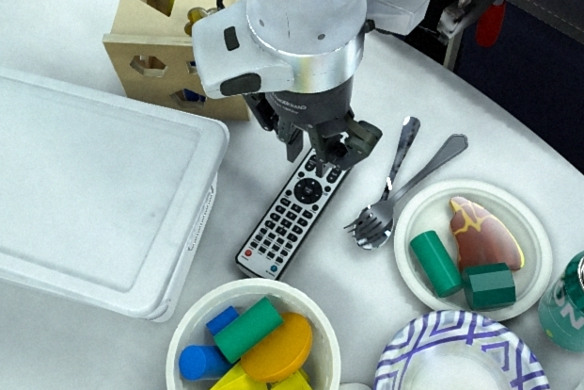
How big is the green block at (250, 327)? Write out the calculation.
Actual span ≈ 6.1 cm
Edges: (221, 351), (275, 308)
Span in the image = √((275 - 221)² + (351 - 308)²) = 69 px
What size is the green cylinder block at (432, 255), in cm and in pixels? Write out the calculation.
Actual span ≈ 6.4 cm
Edges: (420, 233), (454, 293)
Span in the image = √((454 - 420)² + (293 - 233)²) = 69 px
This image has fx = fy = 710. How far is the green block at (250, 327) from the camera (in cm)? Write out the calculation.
Depth = focal length · actual span / span in the image = 710 · 6.1 / 69 = 62.8 cm
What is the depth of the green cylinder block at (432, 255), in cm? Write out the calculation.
Depth = focal length · actual span / span in the image = 710 · 6.4 / 69 = 65.9 cm
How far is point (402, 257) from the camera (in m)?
0.707
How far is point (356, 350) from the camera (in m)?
0.678
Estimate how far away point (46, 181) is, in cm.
66.3
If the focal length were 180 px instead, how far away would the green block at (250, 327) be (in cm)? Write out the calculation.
Depth = focal length · actual span / span in the image = 180 · 6.1 / 69 = 15.9 cm
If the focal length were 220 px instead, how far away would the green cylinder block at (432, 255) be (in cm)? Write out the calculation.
Depth = focal length · actual span / span in the image = 220 · 6.4 / 69 = 20.4 cm
